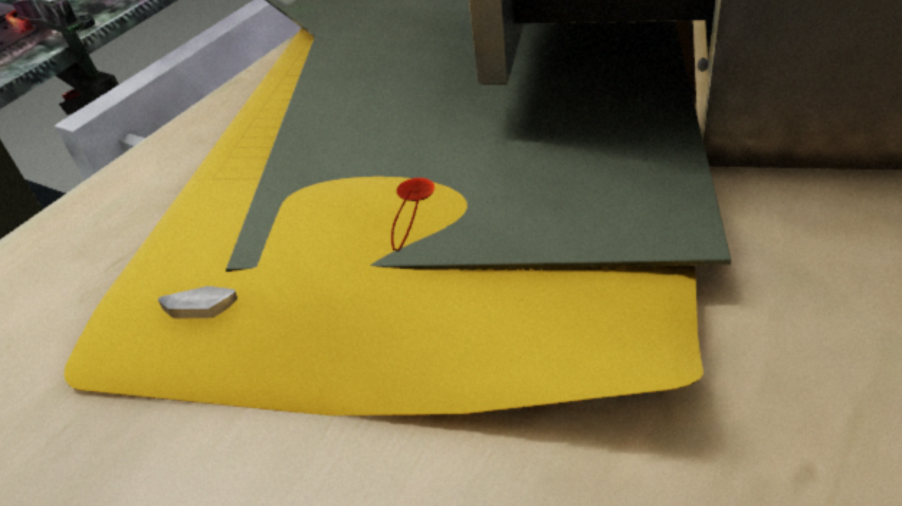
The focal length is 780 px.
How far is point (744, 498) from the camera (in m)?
0.25
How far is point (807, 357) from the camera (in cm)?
28.4
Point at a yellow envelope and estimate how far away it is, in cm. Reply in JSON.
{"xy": [426, 345], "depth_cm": 28.8}
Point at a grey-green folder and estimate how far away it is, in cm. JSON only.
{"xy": [387, 63], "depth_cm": 44.1}
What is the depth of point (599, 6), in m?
0.35
